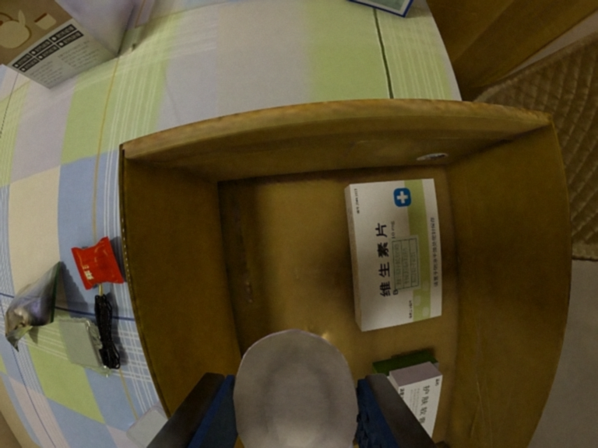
The lateral offset of the red snack packet at (105,270) from the gripper fingertips is 19 cm to the left.
Compared with the fingertips, the black cable at (107,345) sits off to the side by 20 cm to the left.
The lateral offset of the white medicine tablet box at (382,230) from the gripper fingertips is 6 cm to the right.
The gap between the jaw tips and the silver foil pouch at (41,306) is about 29 cm.
